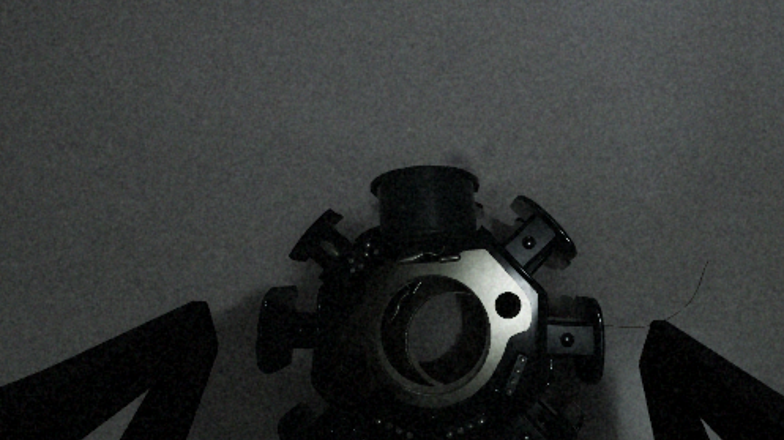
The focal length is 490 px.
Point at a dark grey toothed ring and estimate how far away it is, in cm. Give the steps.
Pixel: (412, 215)
Edge pixels: (257, 327), (603, 327)
Size in the image = 603 − 257 = 346 px
Actual size ≈ 8.7 cm
Distance = focal length × actual size / size in the image = 490 × 8.7 / 346 = 12.3 cm
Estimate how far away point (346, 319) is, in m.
0.125
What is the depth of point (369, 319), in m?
0.126
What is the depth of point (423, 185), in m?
0.119
